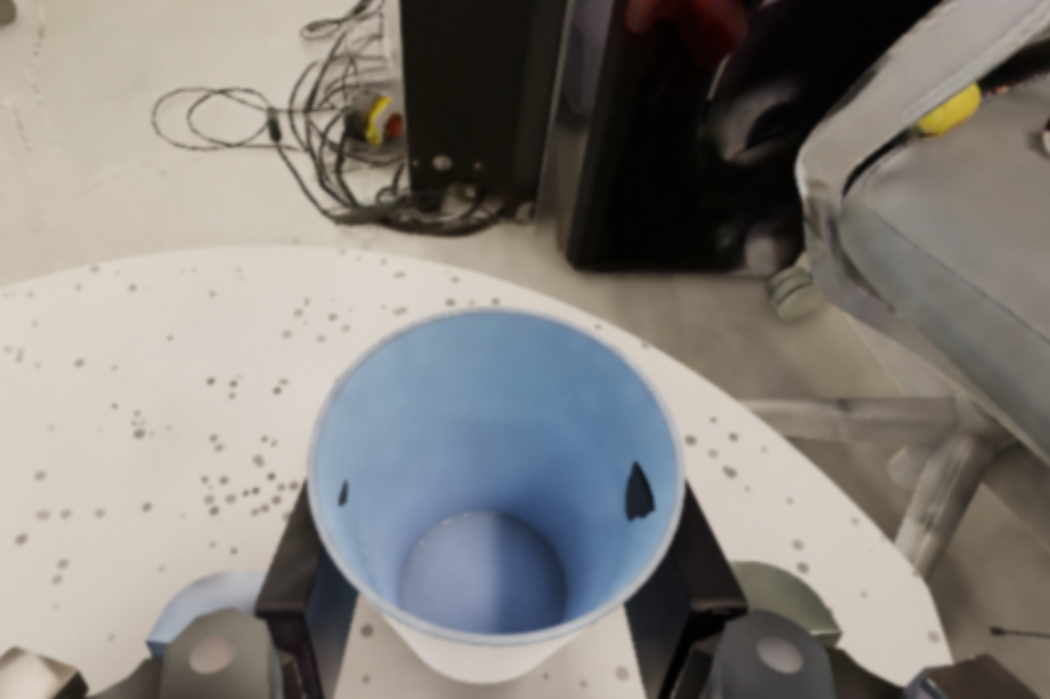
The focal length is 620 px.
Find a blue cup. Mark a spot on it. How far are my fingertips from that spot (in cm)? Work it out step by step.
Where the fingertips would meet: at (489, 486), depth ≈ 11.1 cm
Blue cup: at (443, 417), depth ≈ 11.1 cm
Ahead = object depth - fingertip depth = 11.1 - 11.1 = 0.0 cm
Right of the fingertips ≈ -0.8 cm
Down from the fingertips ≈ -1.2 cm
Distance = √(ahead² + right² + down²) = √(0.0² + (-0.8)² + (-1.2)²) = 1.4 cm
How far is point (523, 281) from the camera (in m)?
0.968
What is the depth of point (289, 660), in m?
0.070
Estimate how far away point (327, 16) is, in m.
1.354
